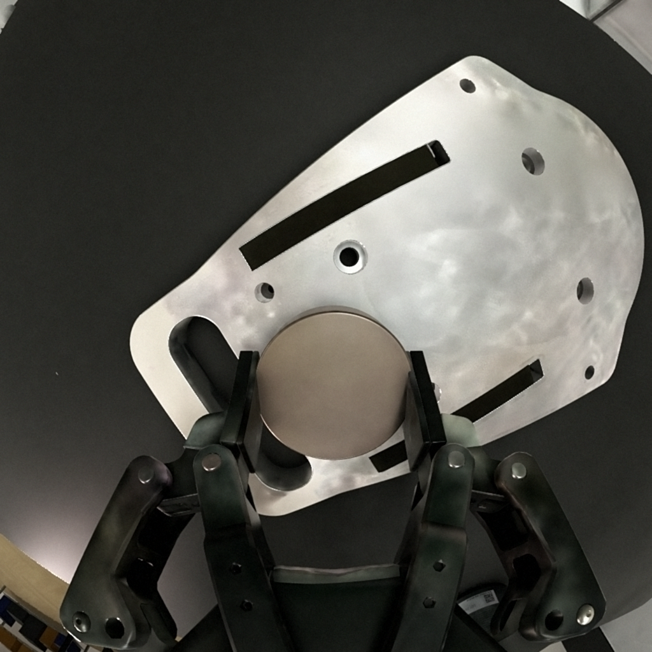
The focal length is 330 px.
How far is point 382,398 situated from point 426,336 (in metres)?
0.041

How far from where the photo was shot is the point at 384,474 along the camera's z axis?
0.149 metres

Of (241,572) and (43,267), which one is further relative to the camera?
(43,267)

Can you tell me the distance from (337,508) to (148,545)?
0.129m

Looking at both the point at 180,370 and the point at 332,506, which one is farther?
the point at 332,506

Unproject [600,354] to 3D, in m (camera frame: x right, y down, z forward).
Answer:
(0.152, 0.016, 0.136)

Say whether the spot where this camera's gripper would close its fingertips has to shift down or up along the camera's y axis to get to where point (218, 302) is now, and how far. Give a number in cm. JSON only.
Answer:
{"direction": "up", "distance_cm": 2.4}

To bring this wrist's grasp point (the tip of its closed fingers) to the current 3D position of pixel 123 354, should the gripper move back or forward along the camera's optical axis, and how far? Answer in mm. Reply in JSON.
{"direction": "forward", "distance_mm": 38}

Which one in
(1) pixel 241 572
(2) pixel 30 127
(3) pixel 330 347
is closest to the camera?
(1) pixel 241 572

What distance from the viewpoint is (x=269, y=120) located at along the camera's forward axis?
13.6 centimetres

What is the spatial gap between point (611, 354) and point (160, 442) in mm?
270

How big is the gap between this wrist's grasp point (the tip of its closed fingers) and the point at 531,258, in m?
0.102

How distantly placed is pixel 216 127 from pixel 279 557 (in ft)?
0.880

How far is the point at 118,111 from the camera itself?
5.20 inches

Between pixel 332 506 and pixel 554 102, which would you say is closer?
pixel 554 102

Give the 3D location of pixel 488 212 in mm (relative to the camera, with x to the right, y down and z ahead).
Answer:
(70, -49, 124)

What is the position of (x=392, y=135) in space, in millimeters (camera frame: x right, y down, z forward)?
(28, -79, 118)

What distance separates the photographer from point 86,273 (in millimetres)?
151

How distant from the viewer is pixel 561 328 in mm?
134

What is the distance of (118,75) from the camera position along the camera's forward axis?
126mm

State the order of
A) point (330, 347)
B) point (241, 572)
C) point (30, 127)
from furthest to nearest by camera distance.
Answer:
point (30, 127) > point (330, 347) > point (241, 572)

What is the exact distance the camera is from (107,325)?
0.157 meters

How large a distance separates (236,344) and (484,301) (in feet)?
0.360

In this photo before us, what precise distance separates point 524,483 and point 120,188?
0.214 metres

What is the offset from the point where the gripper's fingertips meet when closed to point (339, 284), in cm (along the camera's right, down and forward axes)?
(0.3, -3.1, 0.9)

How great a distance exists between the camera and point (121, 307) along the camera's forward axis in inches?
6.10

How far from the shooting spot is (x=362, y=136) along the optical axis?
11.8 centimetres
